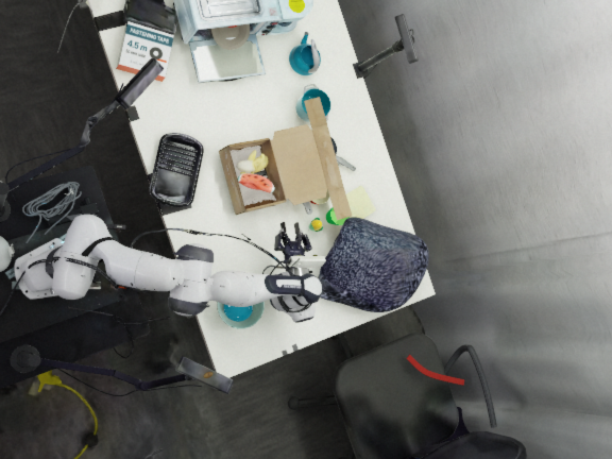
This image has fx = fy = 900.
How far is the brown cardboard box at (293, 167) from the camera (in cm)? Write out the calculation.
Real span ≈ 39.8 cm
Opposite edges: (227, 185), (335, 156)
Apparent span = √((335 - 227)² + (185 - 156)²) = 112 px
Depth = focal length × real span / apparent span = 900 × 39.8 / 112 = 319.8 cm
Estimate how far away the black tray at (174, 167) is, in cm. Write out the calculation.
Real span ≈ 26.0 cm
Opposite edges: (168, 205), (184, 134)
Apparent span = √((184 - 168)² + (205 - 134)²) = 73 px
Depth = focal length × real span / apparent span = 900 × 26.0 / 73 = 320.5 cm
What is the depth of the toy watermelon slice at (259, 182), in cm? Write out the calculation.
Real span ≈ 12.9 cm
Opposite edges: (238, 177), (273, 186)
Apparent span = √((273 - 238)² + (186 - 177)²) = 36 px
Depth = focal length × real span / apparent span = 900 × 12.9 / 36 = 322.5 cm
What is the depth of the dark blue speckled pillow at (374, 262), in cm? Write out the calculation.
Real span ≈ 32.2 cm
Opposite edges: (361, 309), (386, 226)
Apparent span = √((386 - 361)² + (309 - 226)²) = 87 px
Depth = focal length × real span / apparent span = 900 × 32.2 / 87 = 333.1 cm
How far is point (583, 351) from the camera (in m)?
3.258
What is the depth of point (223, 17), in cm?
306.9
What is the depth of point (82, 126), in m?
3.766
